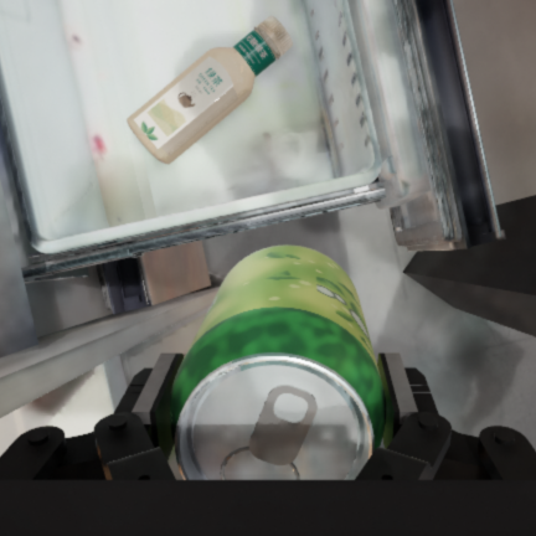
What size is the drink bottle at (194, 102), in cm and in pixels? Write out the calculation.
True size ~ 17.9 cm
Opposite edges: (144, 145), (270, 38)
Apparent size = sqrt((270 - 144)**2 + (145 - 38)**2) = 165 px
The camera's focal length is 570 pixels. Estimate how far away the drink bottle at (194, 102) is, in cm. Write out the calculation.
Distance = focal length * true size / apparent size = 570 * 17.9 / 165 = 61.8 cm
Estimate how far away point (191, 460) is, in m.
0.164
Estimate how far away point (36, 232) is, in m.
0.535
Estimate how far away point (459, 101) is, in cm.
49.1
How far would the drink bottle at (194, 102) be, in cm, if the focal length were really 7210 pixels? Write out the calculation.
Distance = focal length * true size / apparent size = 7210 * 17.9 / 165 = 782.2 cm
